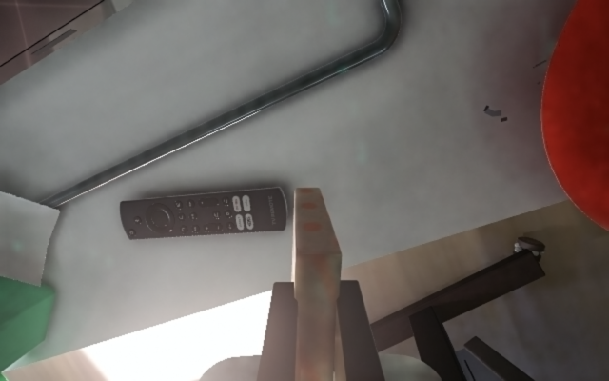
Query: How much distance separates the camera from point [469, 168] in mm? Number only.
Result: 247
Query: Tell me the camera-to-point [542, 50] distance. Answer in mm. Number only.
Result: 222
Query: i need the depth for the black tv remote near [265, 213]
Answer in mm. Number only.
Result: 265
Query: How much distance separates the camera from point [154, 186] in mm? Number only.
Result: 296
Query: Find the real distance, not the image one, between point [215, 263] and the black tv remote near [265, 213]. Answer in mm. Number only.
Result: 84
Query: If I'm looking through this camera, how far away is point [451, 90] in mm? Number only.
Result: 237
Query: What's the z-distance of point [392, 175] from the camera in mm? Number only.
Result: 258
